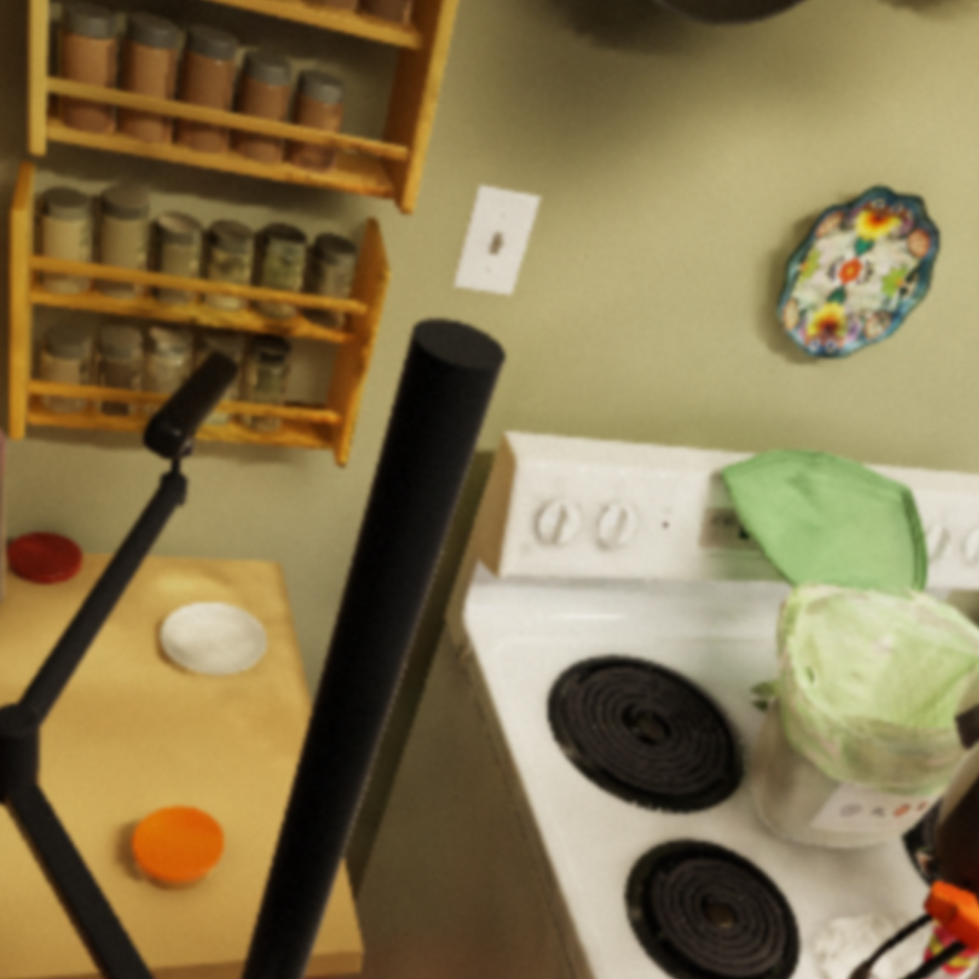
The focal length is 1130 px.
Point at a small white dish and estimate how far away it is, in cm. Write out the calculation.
Location: (206, 625)
Edges: (162, 637), (266, 637)
Size in pixels = 266 - 162 = 104 px
Real size: about 10.6 cm
Depth = focal length * real size / size in pixels = 1130 * 10.6 / 104 = 115.2 cm
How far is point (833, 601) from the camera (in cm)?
126.1
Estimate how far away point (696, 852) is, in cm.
122.1
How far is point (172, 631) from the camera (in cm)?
121.0
